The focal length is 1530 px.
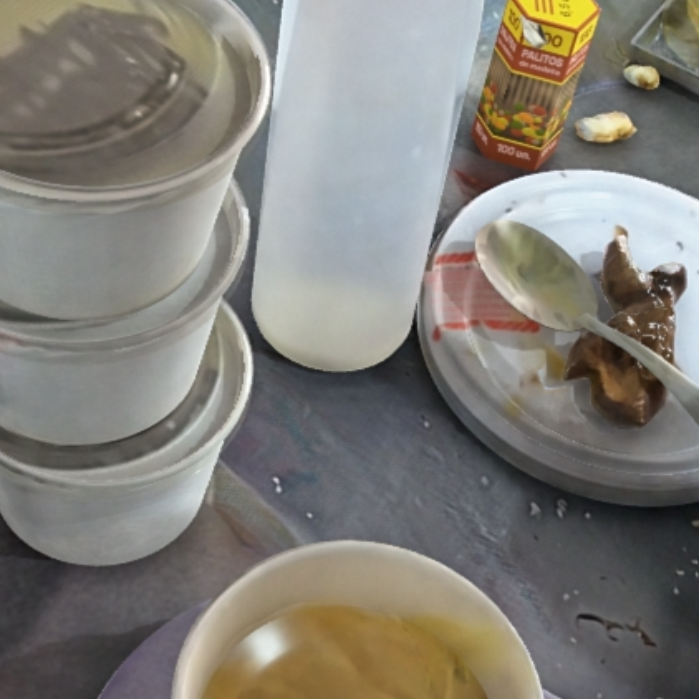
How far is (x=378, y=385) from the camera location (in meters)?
0.61

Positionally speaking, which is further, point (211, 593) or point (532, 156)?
point (532, 156)

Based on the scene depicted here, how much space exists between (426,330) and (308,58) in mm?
154

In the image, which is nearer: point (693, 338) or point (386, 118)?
point (386, 118)

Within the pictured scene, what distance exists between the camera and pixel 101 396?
471mm

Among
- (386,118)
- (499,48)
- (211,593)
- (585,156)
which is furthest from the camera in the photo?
(585,156)

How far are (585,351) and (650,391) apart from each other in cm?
3.0

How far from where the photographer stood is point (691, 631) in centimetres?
55.9

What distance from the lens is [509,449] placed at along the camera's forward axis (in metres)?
0.59

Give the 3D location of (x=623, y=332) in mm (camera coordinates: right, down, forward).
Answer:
(111, -7, 616)

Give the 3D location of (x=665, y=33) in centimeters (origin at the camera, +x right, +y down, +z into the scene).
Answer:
(16.0, -16.0, 77.2)

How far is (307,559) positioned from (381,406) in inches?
6.74

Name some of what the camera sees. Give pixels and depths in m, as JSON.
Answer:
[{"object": "metal spoon", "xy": [515, 255], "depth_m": 0.638}, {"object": "translucent plastic bottle", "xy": [368, 106], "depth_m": 0.505}]

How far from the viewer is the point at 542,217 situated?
2.224 ft

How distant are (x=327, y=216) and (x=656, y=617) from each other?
0.624 feet

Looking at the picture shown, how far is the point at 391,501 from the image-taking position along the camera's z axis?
22.83 inches

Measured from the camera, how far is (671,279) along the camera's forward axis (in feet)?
2.11

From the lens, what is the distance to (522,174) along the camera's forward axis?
0.70 metres
